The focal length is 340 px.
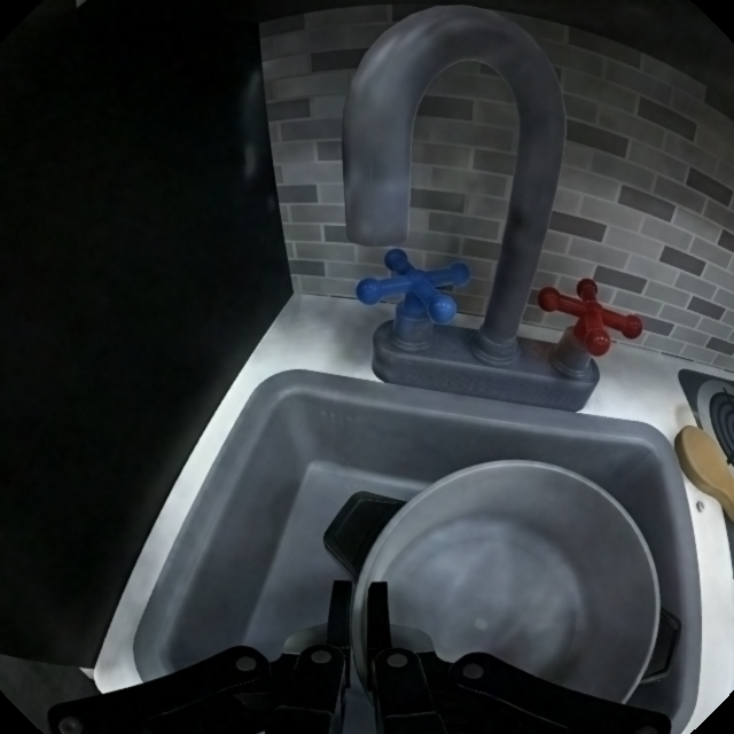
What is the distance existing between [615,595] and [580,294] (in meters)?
0.154

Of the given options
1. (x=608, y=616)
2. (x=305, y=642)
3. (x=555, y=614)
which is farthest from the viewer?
(x=555, y=614)

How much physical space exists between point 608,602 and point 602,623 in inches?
0.43

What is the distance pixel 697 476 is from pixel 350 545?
7.64 inches

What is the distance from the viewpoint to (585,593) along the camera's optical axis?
121 millimetres

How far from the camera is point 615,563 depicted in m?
0.106

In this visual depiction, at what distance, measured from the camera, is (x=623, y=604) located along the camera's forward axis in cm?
9.1

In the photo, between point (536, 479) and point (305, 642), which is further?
point (536, 479)

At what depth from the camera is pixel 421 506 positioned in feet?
0.402

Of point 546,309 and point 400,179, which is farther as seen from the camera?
point 546,309

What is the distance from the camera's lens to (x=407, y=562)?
149 millimetres

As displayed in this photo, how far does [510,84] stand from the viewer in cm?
7.5

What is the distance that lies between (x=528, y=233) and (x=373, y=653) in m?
0.152

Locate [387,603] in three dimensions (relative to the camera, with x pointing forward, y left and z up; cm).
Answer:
(9.1, -0.7, -7.7)

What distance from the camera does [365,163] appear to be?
71mm

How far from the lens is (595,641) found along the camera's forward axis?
0.308ft

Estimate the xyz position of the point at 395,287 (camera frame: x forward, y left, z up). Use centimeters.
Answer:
(14.8, -1.3, 3.6)
